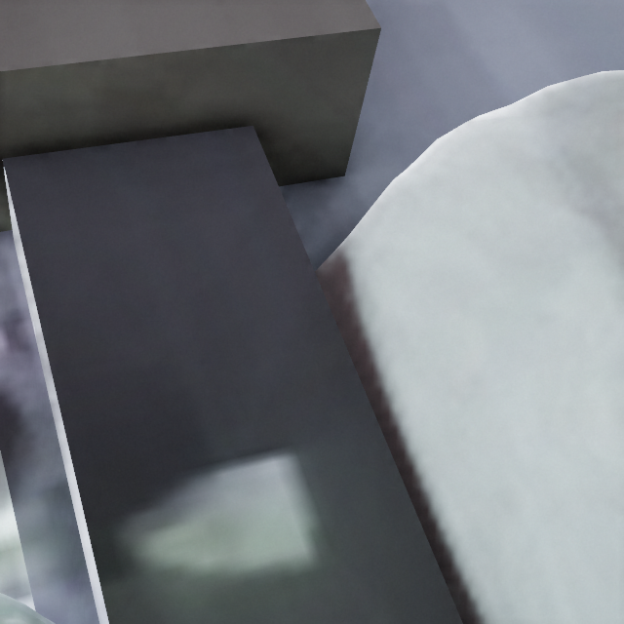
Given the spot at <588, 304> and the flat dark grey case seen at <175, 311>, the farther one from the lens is the flat dark grey case seen at <175, 311>.
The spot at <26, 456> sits 49.7 cm from the camera.
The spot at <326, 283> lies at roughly 56.9 cm from the camera.
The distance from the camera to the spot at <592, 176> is 42.0 cm.
